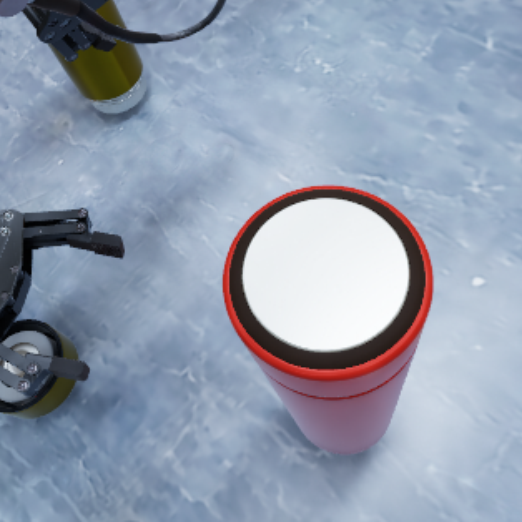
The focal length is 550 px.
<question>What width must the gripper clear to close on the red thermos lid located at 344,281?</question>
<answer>approximately 6.6 cm</answer>
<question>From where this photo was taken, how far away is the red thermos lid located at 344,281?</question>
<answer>approximately 16.4 cm</answer>
